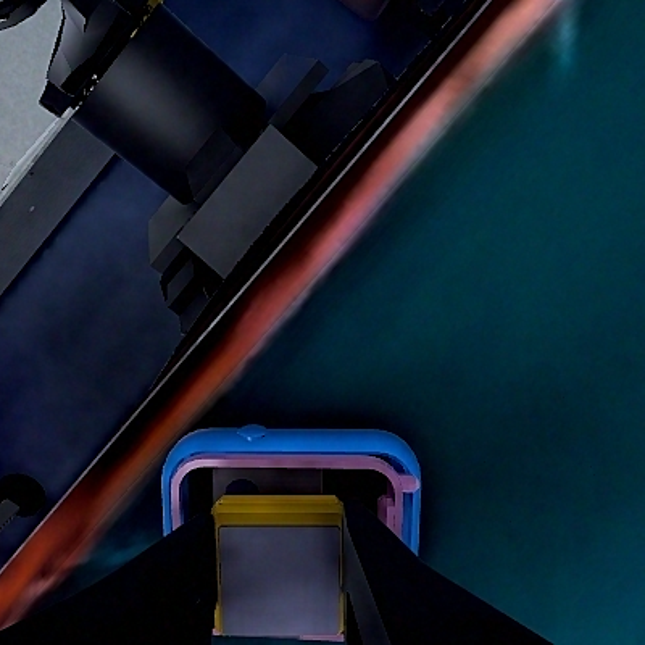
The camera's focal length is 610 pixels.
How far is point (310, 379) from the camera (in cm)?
11.4
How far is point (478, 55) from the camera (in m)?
0.106
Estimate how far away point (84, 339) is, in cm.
87.0
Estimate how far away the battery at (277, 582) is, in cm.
11.0
